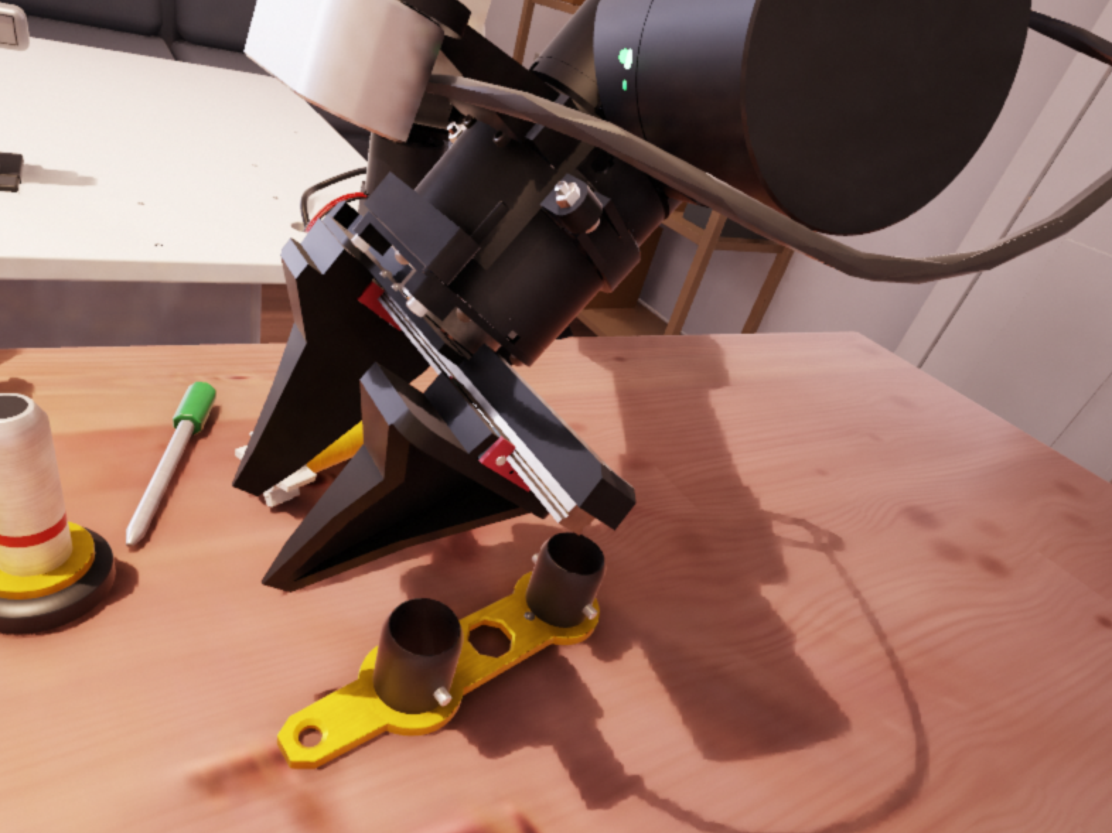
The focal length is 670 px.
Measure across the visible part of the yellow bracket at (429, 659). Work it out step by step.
Physical size ≈ 14.0 cm
Edge pixels: (281, 750), (603, 554)
Apparent size = √((603 - 281)² + (750 - 554)²) = 377 px
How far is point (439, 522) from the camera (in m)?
0.194
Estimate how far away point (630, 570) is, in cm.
32.1
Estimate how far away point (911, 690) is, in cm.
29.8
